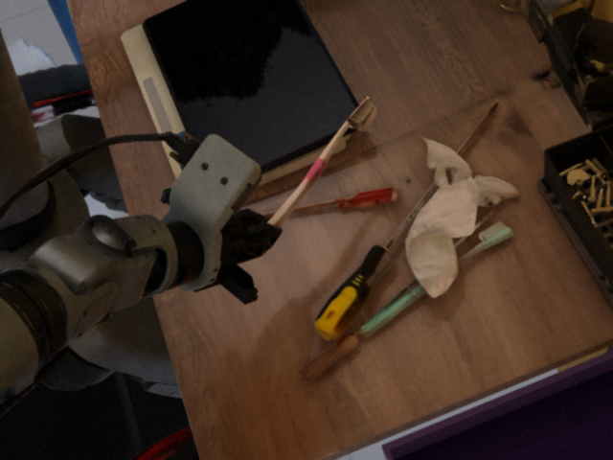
The black screw bit tray seen at (600, 270) has a depth from the camera of 0.727 metres.
The pink-gripped toothbrush seen at (361, 112) sits 0.752 metres from the camera.
The z-distance from the camera to the red screwdriver seen at (383, 198) is 0.796 metres.
By my estimate, the green toothbrush seen at (398, 305) is 0.739 metres from the camera.
The distance between the lens and pixel (359, 113) is 0.752 metres.
